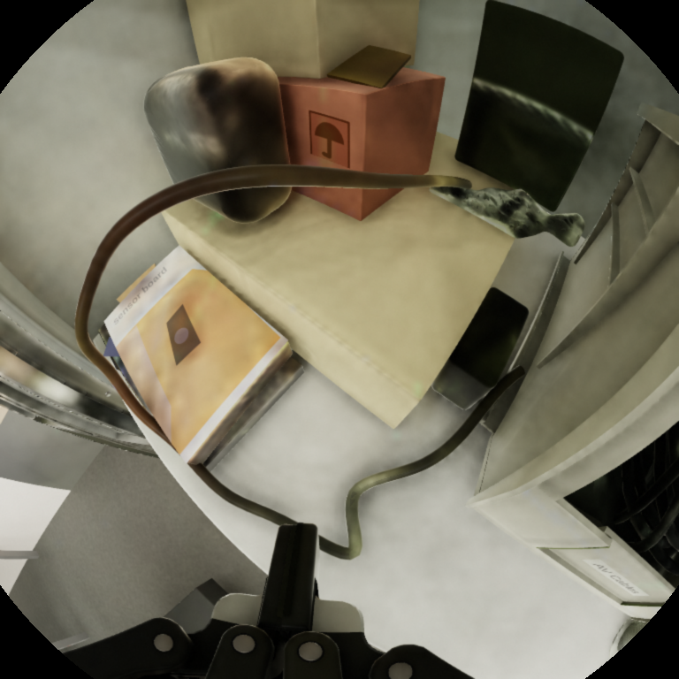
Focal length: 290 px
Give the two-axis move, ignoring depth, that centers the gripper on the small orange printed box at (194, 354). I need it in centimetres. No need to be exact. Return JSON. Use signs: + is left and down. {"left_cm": 7, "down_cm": -4}
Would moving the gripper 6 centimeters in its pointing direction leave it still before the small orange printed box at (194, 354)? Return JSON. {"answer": true}
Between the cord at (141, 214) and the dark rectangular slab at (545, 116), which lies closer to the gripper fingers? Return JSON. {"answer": "cord"}
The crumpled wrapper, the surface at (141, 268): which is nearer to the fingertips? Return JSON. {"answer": "crumpled wrapper"}
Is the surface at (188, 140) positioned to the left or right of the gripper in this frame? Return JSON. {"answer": "left"}
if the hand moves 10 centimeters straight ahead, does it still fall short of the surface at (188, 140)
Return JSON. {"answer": false}
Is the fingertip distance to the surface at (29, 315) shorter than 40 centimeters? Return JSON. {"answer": true}
